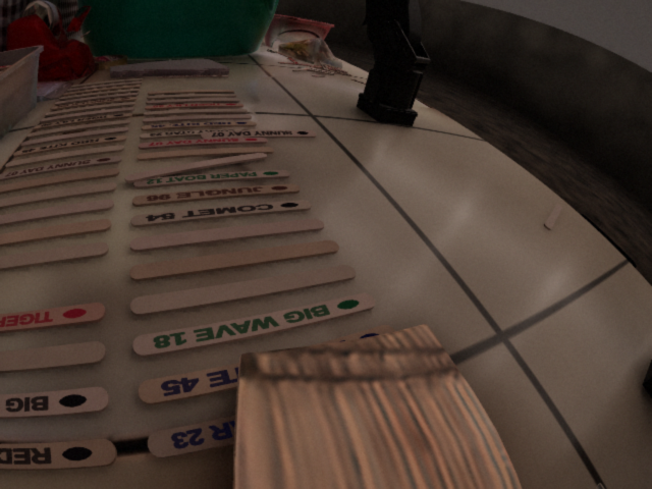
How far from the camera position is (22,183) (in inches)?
6.26

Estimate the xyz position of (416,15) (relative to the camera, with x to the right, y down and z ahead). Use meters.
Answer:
(0.117, -0.297, 0.341)

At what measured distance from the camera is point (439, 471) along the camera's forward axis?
69 mm

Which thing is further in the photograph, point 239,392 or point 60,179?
point 60,179

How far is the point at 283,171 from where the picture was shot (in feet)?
0.779

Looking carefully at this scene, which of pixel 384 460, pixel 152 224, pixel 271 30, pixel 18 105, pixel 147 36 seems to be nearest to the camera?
pixel 384 460

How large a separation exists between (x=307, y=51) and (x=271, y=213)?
65.3 cm

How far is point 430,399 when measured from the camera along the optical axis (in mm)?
90

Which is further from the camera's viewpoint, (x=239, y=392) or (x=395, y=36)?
(x=395, y=36)

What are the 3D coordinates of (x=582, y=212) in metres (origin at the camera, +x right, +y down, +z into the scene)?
(1.389, -0.174, 1.384)

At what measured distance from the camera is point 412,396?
0.297 ft

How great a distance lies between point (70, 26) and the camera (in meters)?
0.305

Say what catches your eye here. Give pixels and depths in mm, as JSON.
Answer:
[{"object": "loose stick", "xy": [233, 333], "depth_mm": 126}]

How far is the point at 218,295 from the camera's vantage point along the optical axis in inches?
5.47

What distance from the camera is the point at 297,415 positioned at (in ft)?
0.254

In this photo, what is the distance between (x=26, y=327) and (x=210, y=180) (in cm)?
14.6

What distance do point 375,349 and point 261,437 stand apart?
0.051 meters

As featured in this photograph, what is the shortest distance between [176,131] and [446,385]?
27.7 centimetres
